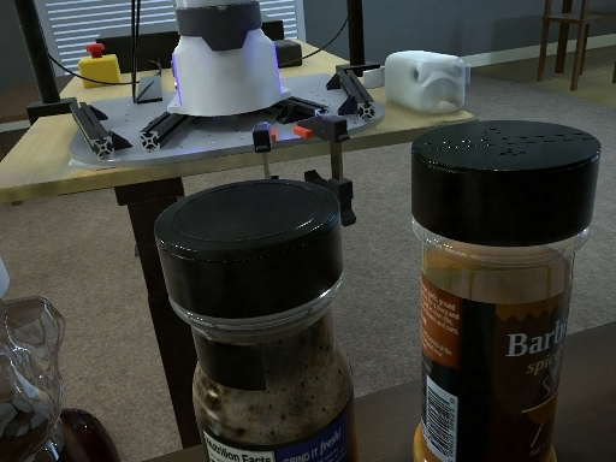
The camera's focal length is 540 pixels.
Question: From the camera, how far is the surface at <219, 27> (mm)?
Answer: 709 millimeters or so.

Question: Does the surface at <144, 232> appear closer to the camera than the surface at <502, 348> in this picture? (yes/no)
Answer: no

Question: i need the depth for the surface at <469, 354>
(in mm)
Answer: The surface at <469, 354> sits about 173 millimeters away.

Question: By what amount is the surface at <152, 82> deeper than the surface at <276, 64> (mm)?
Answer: It's 373 millimeters deeper.

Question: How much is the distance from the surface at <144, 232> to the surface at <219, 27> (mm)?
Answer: My estimate is 302 millimeters.

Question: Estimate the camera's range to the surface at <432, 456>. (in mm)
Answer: 207 millimeters or so.

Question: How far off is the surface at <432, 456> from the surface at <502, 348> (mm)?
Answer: I'd say 65 millimeters.

